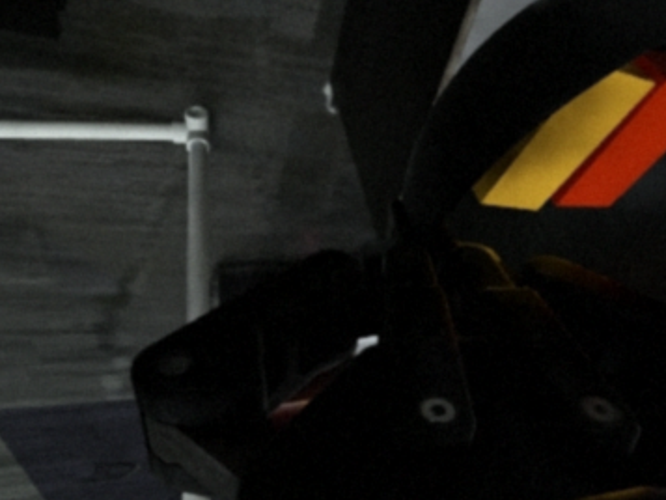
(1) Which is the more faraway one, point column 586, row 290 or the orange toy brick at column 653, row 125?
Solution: the orange toy brick at column 653, row 125
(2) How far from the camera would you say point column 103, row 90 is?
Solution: 872 mm
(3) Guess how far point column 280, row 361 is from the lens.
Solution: 107 mm
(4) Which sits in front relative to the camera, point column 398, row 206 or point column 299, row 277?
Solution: point column 299, row 277
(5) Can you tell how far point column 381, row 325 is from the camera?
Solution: 124 mm
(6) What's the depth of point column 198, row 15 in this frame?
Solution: 797 mm
